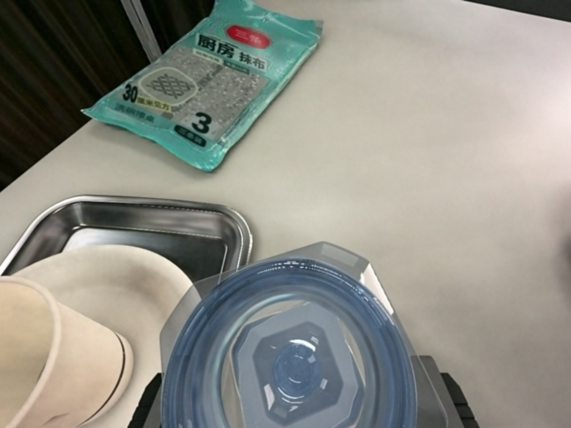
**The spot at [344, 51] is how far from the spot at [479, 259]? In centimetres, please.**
32.0 centimeters

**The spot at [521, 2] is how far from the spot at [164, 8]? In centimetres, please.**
117.4 centimeters

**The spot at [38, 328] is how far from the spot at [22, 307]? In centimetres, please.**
2.7 centimeters

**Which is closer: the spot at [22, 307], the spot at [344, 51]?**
the spot at [22, 307]

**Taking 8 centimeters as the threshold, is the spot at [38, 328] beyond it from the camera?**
yes

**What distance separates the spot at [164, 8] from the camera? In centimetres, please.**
57.5 centimeters

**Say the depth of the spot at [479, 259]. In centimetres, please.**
21.9 centimeters

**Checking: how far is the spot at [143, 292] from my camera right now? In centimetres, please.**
21.3 centimeters

